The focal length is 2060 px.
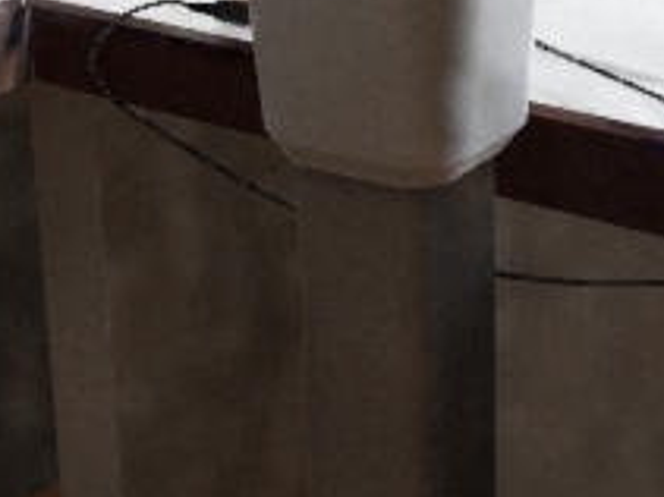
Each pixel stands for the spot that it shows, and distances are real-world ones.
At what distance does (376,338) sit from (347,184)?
4.14 inches

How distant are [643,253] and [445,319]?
914 mm

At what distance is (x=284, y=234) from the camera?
7.296ft

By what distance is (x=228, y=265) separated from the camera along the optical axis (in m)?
2.16

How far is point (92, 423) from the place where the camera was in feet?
6.86

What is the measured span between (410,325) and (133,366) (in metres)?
0.79

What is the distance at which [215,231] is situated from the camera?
212.6 cm

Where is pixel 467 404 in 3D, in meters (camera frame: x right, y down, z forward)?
(0.090, 0.103, 1.385)

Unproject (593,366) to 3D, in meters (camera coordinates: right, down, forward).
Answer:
(0.288, 0.130, 2.306)

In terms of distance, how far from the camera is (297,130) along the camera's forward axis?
1.29 meters

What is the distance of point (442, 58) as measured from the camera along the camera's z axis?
1.22 meters

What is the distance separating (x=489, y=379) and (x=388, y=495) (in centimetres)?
10.5

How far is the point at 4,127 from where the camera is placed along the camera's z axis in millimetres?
2554

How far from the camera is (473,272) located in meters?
1.35

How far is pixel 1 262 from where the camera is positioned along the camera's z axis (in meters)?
2.61

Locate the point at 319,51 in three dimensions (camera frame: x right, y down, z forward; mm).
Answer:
(-8, -120, 1255)

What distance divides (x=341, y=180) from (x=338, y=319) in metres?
0.10
